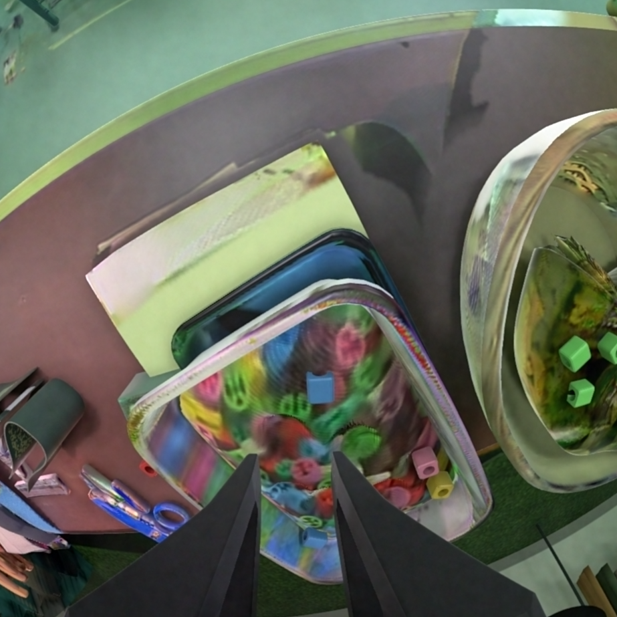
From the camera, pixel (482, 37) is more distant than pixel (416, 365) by 2.4 cm.
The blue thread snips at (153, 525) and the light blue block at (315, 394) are 22.5 cm apart.
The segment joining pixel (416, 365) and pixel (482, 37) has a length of 18.8 cm.
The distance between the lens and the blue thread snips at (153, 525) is 24.1 cm.
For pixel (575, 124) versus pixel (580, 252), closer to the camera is pixel (575, 124).
